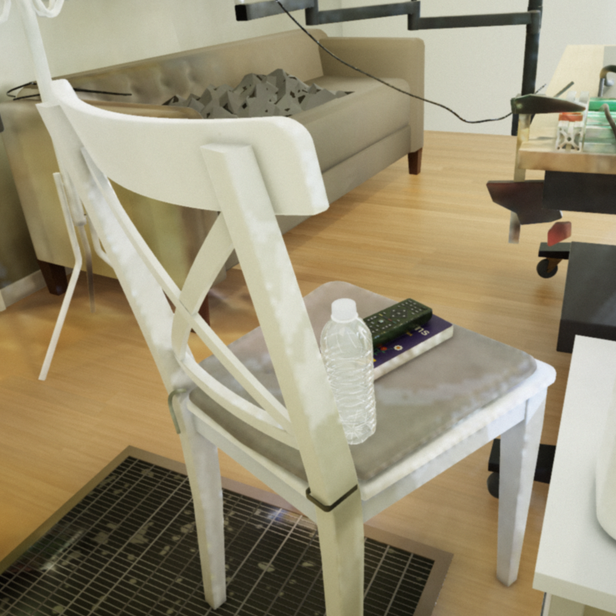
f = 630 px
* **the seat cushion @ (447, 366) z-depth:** 0.930 m
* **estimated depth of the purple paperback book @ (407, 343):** 0.951 m
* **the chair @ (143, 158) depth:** 0.580 m
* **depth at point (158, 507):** 1.408 m
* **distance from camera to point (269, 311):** 0.571 m
